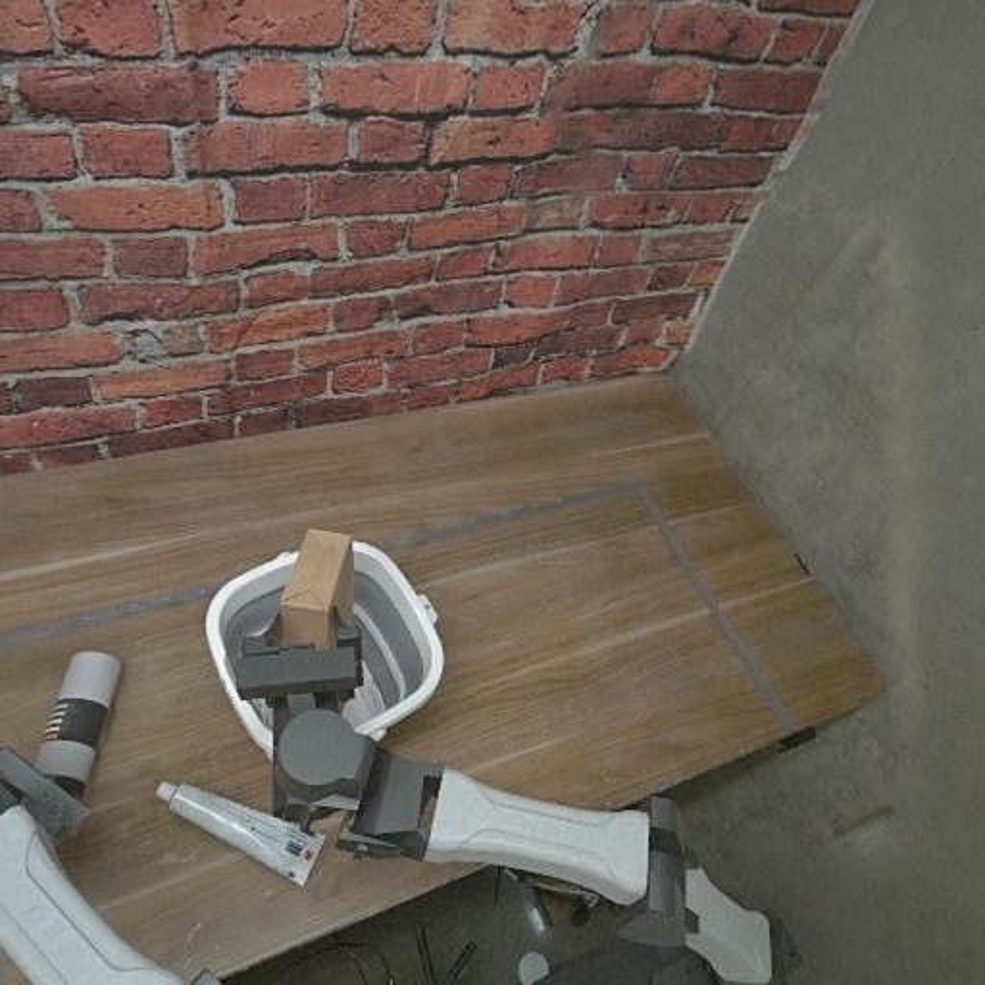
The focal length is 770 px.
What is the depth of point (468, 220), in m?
1.108
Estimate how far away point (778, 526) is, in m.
1.425
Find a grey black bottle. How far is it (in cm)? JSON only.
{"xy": [101, 674], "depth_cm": 93.7}
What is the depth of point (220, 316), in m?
1.051
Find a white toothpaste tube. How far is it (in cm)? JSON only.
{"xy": [277, 839], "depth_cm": 91.1}
